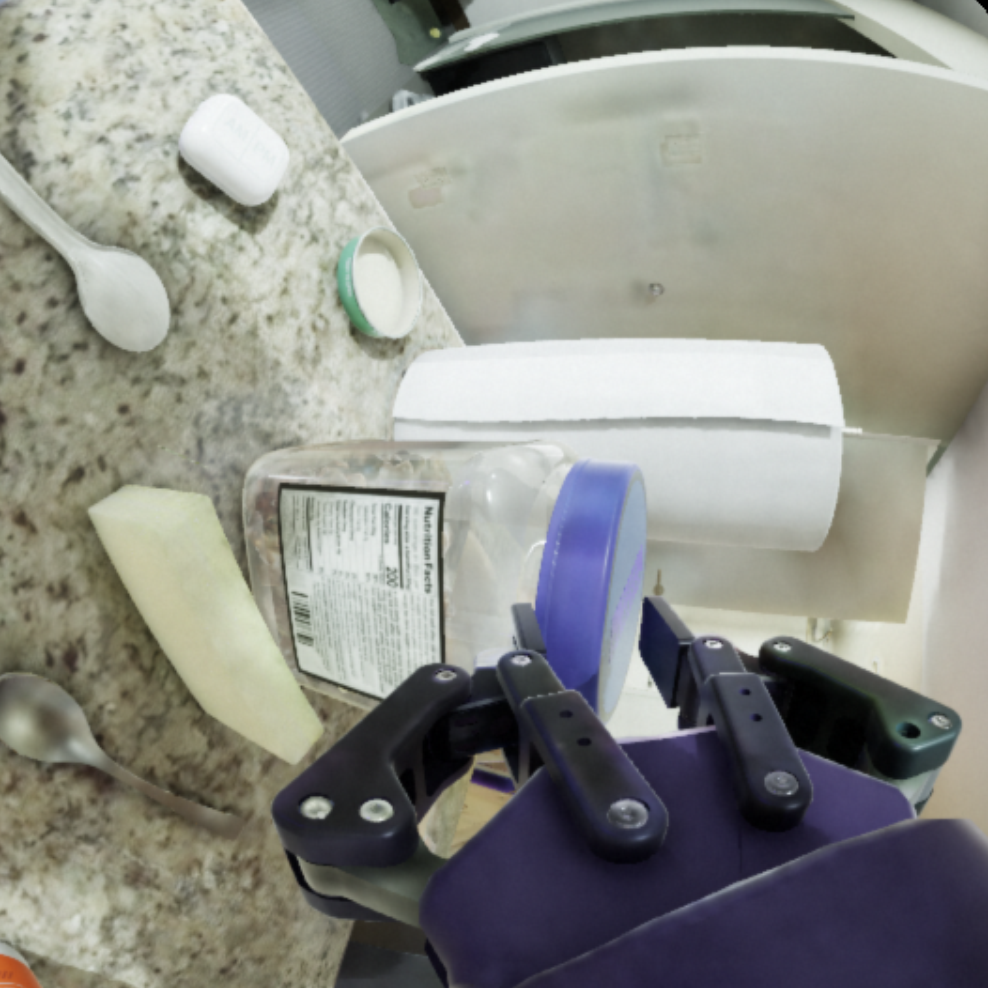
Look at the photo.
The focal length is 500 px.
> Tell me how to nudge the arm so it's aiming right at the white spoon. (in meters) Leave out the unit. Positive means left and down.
[0.170, -0.116]
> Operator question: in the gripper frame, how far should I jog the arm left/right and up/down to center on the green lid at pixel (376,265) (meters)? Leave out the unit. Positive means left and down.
[0.104, -0.169]
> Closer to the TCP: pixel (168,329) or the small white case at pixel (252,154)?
pixel (168,329)
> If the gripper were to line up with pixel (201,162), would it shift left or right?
left
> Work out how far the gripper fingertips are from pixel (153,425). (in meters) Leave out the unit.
0.188
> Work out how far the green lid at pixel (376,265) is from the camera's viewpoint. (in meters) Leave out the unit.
0.300
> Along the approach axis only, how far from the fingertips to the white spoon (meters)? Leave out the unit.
0.005
